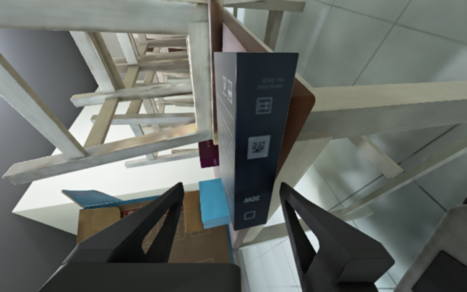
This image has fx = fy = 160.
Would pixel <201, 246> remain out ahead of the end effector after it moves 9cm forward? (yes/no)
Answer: yes
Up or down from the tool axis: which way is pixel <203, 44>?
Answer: up
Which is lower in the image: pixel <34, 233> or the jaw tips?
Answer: pixel <34, 233>
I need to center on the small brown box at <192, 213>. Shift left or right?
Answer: left
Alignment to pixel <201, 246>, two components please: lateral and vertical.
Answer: left: 9.7cm; down: 40.8cm
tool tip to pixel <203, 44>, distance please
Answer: 28.0cm
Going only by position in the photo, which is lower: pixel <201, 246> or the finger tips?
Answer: pixel <201, 246>
